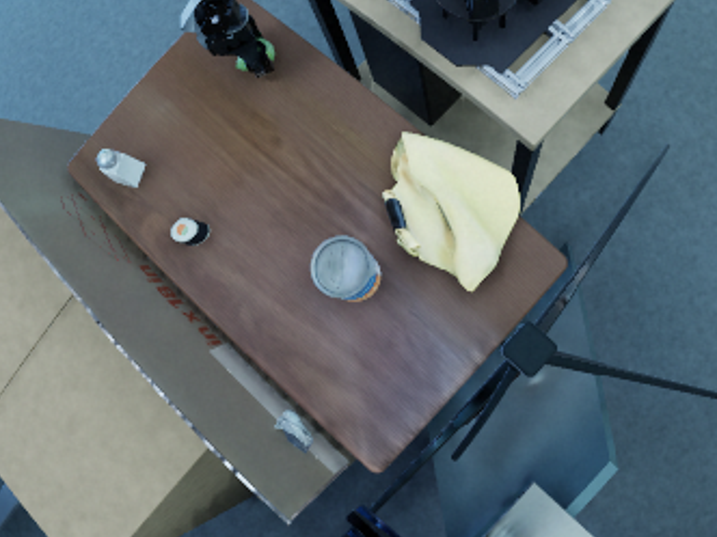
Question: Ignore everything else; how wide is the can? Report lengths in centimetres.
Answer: About 7.5cm across.

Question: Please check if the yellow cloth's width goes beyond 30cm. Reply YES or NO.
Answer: NO

